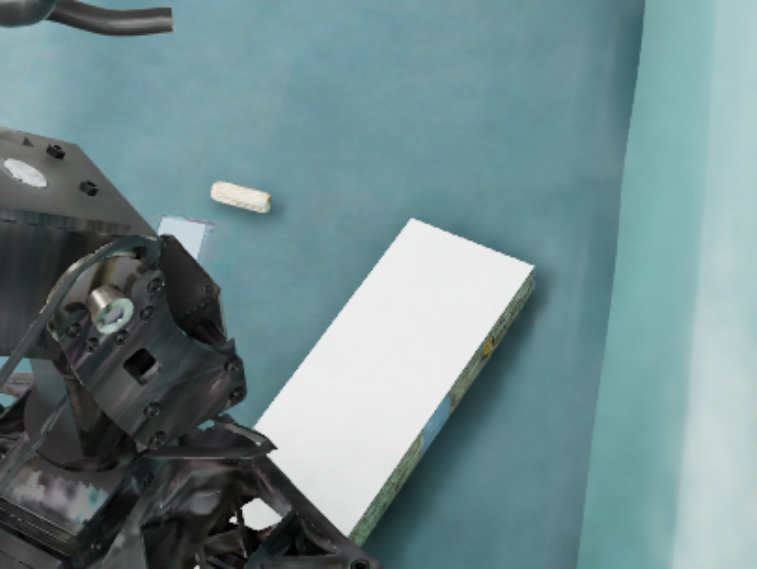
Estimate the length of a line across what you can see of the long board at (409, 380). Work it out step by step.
Actual size ≈ 5.4 cm
Edges: (330, 327), (453, 410)
Apparent size = √((453 − 330)² + (410 − 327)²) = 148 px
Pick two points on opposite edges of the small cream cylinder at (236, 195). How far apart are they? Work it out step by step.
Actual size ≈ 2.4 cm
Edges: (212, 190), (270, 204)
Apparent size = √((270 − 212)² + (204 − 190)²) = 60 px
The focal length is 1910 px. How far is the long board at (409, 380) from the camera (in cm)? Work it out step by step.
Distance = focal length × actual size / apparent size = 1910 × 5.4 / 148 = 69.7 cm
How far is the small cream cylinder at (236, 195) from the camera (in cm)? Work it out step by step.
Distance = focal length × actual size / apparent size = 1910 × 2.4 / 60 = 76.4 cm
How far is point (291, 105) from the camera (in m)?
0.80
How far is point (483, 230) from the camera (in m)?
0.74
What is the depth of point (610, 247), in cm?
72.7
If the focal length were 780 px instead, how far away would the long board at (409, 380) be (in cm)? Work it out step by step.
Distance = focal length × actual size / apparent size = 780 × 5.4 / 148 = 28.5 cm
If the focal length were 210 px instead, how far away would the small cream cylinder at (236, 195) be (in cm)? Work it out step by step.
Distance = focal length × actual size / apparent size = 210 × 2.4 / 60 = 8.4 cm
